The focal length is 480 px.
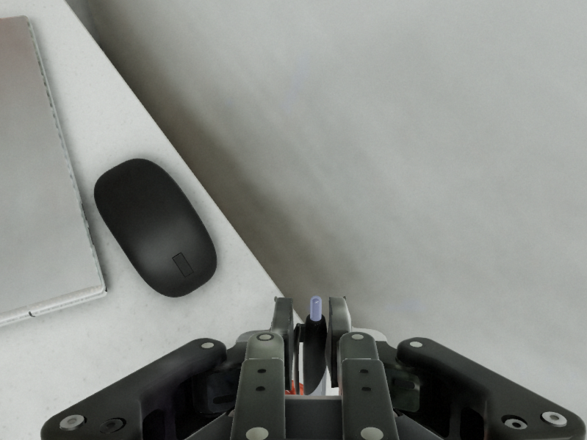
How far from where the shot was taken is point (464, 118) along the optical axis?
212 mm

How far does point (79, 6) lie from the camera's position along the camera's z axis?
724 millimetres

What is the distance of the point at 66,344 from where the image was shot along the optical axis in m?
0.363

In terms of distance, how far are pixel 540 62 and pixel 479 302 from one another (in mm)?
166

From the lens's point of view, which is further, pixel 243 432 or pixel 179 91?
pixel 179 91

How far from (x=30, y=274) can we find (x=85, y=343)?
0.065 m

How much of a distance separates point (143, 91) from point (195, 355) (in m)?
0.630

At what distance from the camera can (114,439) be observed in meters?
0.109

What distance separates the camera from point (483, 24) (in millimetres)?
177

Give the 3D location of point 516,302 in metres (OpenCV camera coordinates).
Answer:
(0.123, 0.045, 0.260)

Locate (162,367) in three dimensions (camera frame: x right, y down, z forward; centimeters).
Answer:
(-3.8, 4.3, 14.0)

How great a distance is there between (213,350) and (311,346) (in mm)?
56

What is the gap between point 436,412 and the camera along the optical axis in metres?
0.153

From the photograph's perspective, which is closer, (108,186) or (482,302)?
(482,302)

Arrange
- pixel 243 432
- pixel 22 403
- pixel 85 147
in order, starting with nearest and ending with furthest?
1. pixel 243 432
2. pixel 22 403
3. pixel 85 147

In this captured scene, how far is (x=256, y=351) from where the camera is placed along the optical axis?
0.491 feet

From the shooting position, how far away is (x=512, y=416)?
11.4 centimetres
